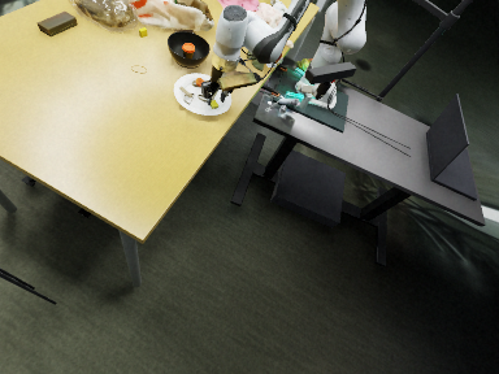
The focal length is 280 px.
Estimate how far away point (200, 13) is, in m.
1.226
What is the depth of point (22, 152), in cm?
80.8
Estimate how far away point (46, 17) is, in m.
1.091
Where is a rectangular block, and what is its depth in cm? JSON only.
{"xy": [64, 17], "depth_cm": 107.5}
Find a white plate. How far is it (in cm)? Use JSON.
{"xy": [200, 105], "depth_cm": 109.0}
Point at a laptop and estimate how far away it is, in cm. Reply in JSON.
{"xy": [447, 147], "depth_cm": 133.4}
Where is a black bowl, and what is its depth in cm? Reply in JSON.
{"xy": [200, 56], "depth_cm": 121.4}
